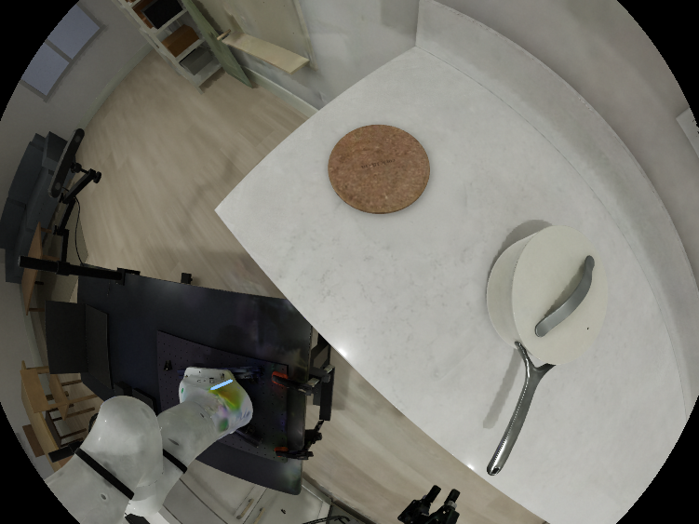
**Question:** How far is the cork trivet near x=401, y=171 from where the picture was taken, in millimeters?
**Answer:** approx. 432 mm

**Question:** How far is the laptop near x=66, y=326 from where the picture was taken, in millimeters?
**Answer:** approx. 589 mm

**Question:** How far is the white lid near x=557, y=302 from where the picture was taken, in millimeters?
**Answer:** approx. 275 mm

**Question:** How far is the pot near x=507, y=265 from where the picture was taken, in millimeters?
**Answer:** approx. 322 mm

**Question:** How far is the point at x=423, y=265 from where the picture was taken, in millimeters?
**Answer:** approx. 418 mm

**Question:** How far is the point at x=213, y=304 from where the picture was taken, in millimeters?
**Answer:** approx. 621 mm

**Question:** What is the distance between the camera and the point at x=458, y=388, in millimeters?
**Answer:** approx. 383 mm

